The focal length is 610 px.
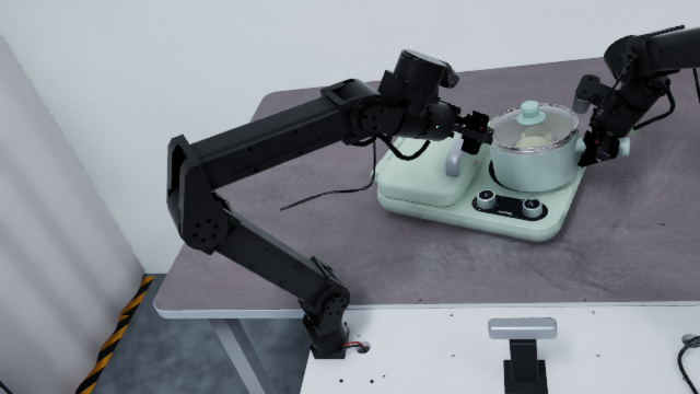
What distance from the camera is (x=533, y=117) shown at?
1074 millimetres

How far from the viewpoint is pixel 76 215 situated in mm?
2036

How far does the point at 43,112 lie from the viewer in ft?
6.330

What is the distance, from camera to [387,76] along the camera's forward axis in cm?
82.0

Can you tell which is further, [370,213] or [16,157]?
[16,157]

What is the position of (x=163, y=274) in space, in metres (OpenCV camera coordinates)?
(-0.738, 0.305, 2.423)

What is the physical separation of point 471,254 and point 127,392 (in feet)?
4.652

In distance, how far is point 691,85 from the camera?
1.344 metres

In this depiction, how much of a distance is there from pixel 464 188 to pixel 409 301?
243mm

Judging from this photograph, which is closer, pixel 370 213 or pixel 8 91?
pixel 370 213

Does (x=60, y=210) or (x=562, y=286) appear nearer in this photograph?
(x=562, y=286)

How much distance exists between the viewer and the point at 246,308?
1.123 m

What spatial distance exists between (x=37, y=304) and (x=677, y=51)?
5.938ft

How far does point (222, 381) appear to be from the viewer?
1.958 meters

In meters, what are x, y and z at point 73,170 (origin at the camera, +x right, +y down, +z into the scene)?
(-0.922, -0.089, 2.042)

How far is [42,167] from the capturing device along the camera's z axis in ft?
6.253

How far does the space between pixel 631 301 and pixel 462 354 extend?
0.909ft
